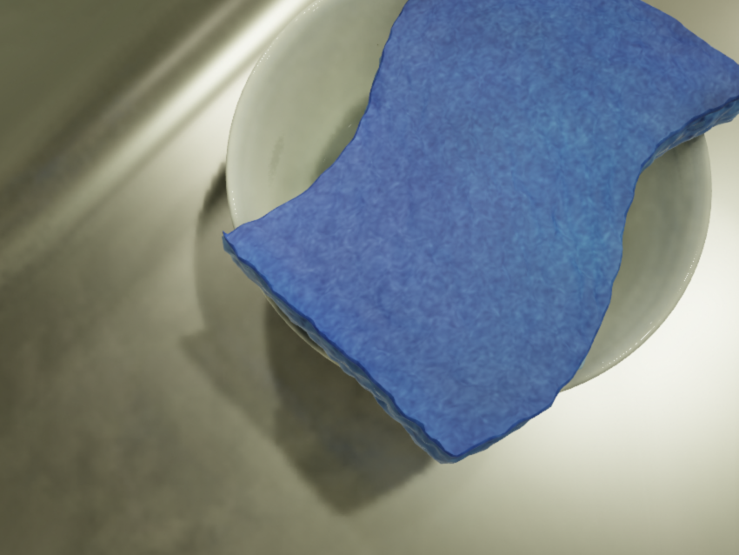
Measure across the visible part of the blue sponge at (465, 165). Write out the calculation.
Actual size ≈ 6.6 cm
Edges: (370, 90), (612, 282)
Size in pixels = √((612 − 370)² + (282 − 90)²) = 309 px
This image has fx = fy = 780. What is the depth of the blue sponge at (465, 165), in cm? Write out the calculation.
Distance from the camera = focal length × actual size ÷ size in pixels = 780 × 6.6 ÷ 309 = 16.7 cm
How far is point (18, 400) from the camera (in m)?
0.231
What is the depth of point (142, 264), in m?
0.242
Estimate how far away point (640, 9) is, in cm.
18.0
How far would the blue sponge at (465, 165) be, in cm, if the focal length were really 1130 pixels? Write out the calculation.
Distance from the camera = focal length × actual size ÷ size in pixels = 1130 × 6.6 ÷ 309 = 24.1 cm
